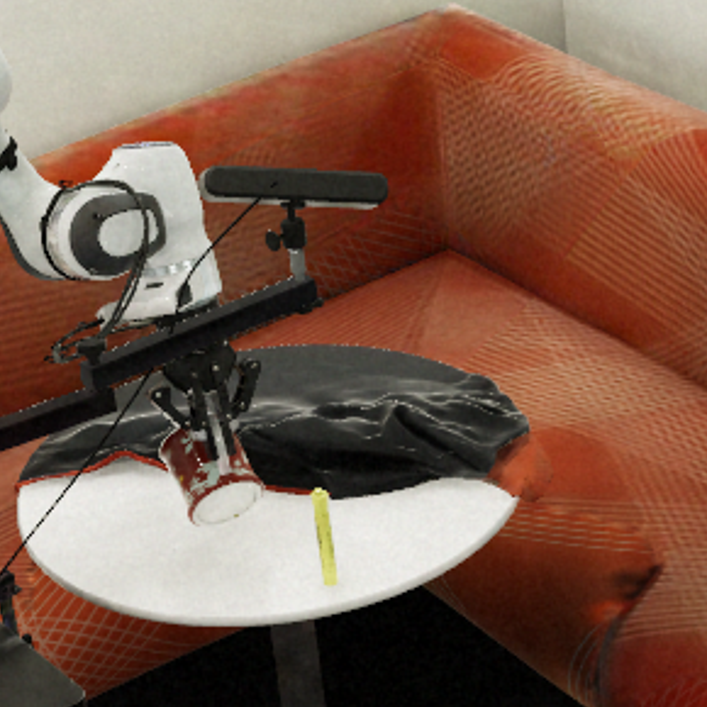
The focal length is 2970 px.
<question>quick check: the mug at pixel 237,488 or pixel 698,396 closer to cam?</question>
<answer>mug at pixel 237,488</answer>
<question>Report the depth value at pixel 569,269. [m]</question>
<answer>4.29</answer>
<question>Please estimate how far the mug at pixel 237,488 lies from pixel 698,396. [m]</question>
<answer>0.97</answer>
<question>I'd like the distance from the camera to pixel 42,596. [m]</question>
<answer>3.83</answer>
